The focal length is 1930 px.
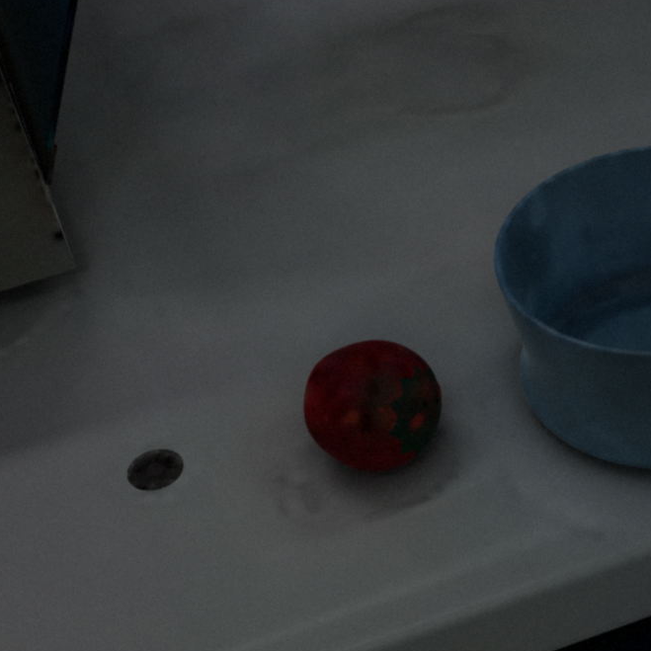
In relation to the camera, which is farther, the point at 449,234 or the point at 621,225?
the point at 449,234

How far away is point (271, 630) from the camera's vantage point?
0.62 m

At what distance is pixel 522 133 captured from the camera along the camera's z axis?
2.653 feet

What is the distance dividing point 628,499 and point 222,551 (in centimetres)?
13.7

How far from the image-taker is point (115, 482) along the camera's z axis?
0.69 meters

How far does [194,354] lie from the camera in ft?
2.40

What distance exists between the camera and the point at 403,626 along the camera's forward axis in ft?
2.01

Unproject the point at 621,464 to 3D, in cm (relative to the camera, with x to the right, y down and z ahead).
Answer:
(10.0, 4.7, 65.2)

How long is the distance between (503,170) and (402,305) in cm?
9.0

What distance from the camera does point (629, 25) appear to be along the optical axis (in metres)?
0.86

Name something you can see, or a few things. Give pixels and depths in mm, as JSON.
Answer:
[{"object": "small red fruit", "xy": [394, 404], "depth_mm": 644}, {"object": "blue bowl", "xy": [646, 325], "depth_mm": 697}]

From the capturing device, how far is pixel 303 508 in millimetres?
660

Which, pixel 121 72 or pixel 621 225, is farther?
pixel 121 72

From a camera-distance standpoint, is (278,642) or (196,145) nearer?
(278,642)

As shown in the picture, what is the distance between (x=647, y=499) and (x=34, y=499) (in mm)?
215

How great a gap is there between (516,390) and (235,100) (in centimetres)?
23.9

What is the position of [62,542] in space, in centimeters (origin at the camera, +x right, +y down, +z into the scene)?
(-9.1, 7.5, 66.5)

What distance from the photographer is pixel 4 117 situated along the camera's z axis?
27.98 inches
